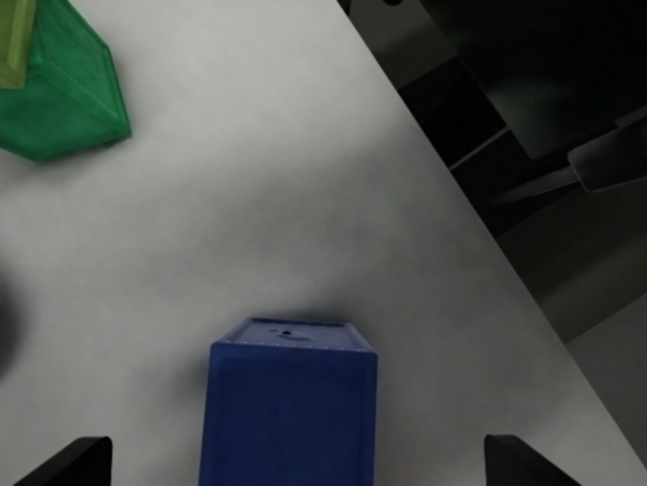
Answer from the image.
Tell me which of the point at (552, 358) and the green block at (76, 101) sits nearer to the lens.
the green block at (76, 101)
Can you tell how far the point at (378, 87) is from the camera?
6 inches
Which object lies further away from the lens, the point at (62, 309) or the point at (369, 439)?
the point at (62, 309)
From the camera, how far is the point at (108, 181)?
6 inches
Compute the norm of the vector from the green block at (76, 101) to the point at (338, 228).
5 inches
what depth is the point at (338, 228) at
6 inches
